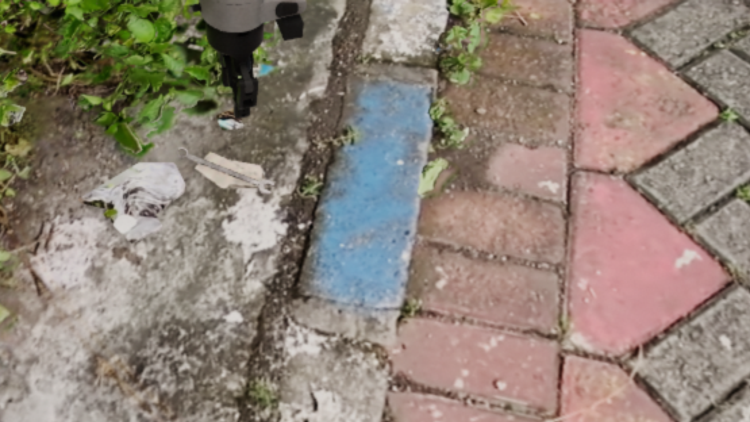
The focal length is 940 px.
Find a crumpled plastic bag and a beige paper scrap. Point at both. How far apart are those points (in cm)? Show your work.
Crumpled plastic bag: pixel (143, 185), depth ≈ 126.5 cm
Beige paper scrap: pixel (253, 171), depth ≈ 132.5 cm
Gap across the image ≈ 14.3 cm
Depth gap = 132.5 − 126.5 = 6.0 cm
Total distance = √(gap across the image² + depth gap²) = √(14.3² + 6.0²) = 15.5 cm
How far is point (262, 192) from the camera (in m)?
1.30
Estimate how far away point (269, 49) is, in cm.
141.8
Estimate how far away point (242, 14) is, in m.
1.15
